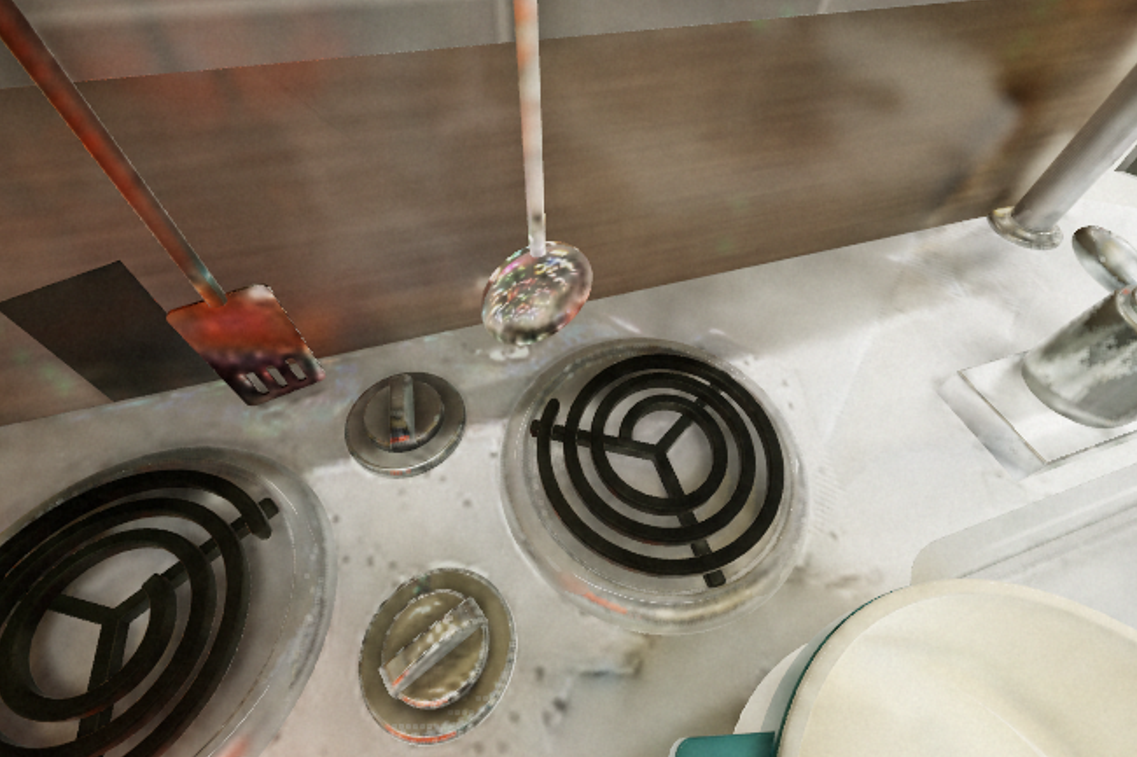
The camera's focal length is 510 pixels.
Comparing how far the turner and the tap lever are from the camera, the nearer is the turner.
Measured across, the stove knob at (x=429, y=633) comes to 3.5 cm.
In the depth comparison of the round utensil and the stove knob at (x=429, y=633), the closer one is the stove knob.
